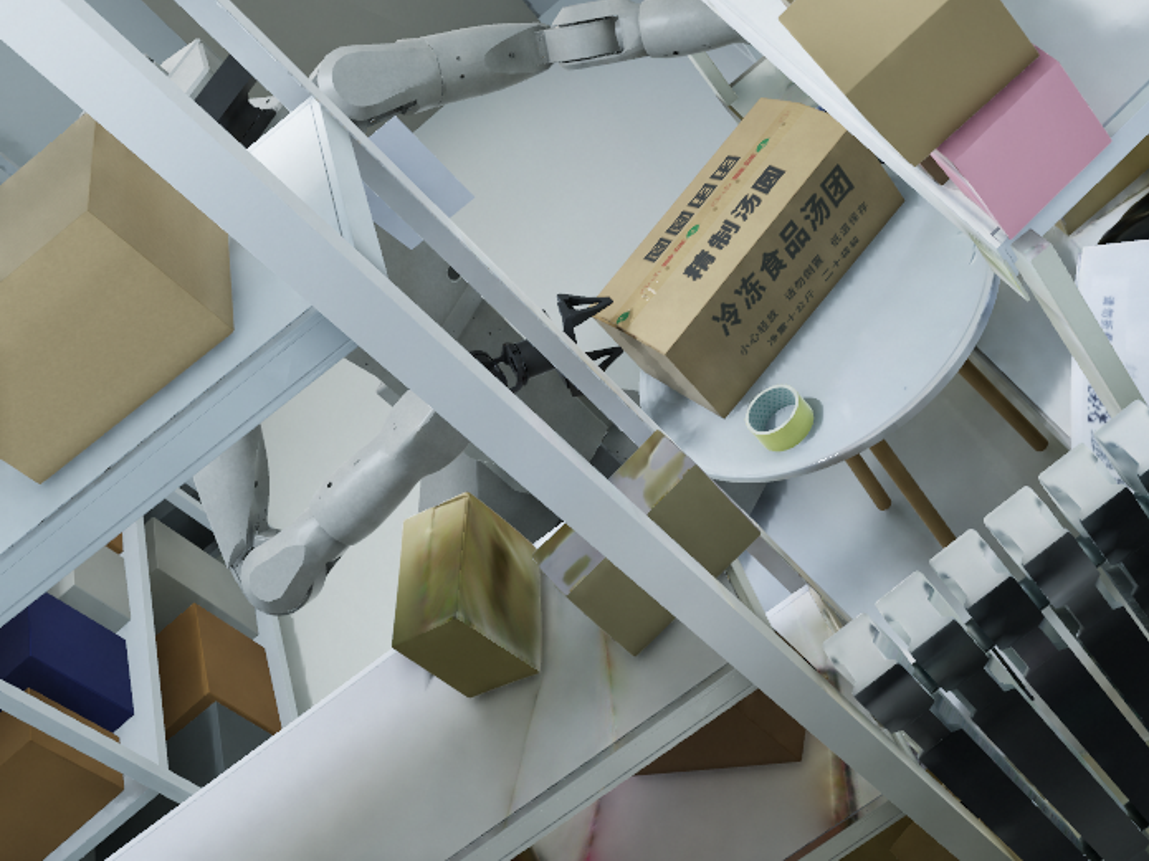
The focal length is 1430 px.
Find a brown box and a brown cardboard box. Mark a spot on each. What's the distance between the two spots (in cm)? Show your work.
Brown box: at (470, 648), depth ≈ 169.2 cm
Brown cardboard box: at (810, 230), depth ≈ 212.4 cm
Offset across the image ≈ 70.9 cm
Depth offset = 212.4 - 169.2 = 43.2 cm
Straight-line distance = sqrt(offset across the image^2 + depth offset^2) = sqrt(70.9^2 + 43.2^2) = 83.0 cm
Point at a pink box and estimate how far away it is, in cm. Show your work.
Pixel: (1052, 114)
Edges: (967, 197), (1076, 88)
Size in pixels = sqrt((1076 - 967)^2 + (197 - 88)^2) = 154 px
True size ≈ 14.3 cm
Distance = focal length * true size / size in pixels = 1430 * 14.3 / 154 = 132.8 cm
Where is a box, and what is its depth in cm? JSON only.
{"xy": [872, 42], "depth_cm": 125.7}
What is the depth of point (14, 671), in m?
2.561
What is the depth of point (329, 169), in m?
1.313
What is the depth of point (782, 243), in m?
2.102
